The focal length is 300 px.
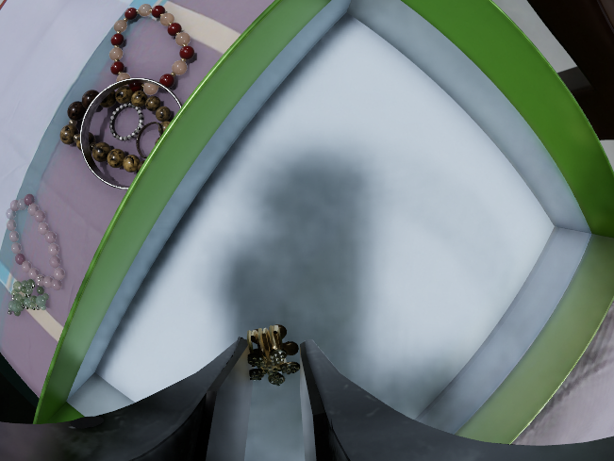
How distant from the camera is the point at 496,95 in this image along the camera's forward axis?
120 mm

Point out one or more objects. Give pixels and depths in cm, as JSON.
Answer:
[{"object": "pink bead bracelet", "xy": [56, 261], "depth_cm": 13.5}, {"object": "gold flower accessory", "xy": [273, 343], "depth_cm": 9.4}, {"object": "red cream bead bracelet", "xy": [165, 79], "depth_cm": 12.8}, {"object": "brown bead bracelet", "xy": [124, 93], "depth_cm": 12.5}, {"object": "green bead bracelet", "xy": [28, 289], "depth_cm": 13.0}, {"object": "silver bangle", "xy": [85, 131], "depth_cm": 12.0}]

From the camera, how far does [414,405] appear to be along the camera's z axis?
17.2cm

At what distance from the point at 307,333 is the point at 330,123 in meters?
0.111

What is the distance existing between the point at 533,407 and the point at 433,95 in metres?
0.179

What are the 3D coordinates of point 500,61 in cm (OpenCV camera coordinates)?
(8.6, -7.4, 9.9)

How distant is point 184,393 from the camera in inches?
2.04

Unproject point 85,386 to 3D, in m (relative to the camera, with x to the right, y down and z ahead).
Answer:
(-0.135, 0.096, 0.132)

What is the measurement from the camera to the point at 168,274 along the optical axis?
14.6cm

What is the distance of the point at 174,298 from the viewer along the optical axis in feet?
0.485

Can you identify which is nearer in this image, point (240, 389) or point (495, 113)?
point (240, 389)

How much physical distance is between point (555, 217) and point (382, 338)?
148mm

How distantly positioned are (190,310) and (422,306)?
13.1cm

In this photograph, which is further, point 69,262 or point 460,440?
point 69,262

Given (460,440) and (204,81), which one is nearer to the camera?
(460,440)

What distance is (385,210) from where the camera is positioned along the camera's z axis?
0.504 feet

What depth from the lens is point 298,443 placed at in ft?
0.548

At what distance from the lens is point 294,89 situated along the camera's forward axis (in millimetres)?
142
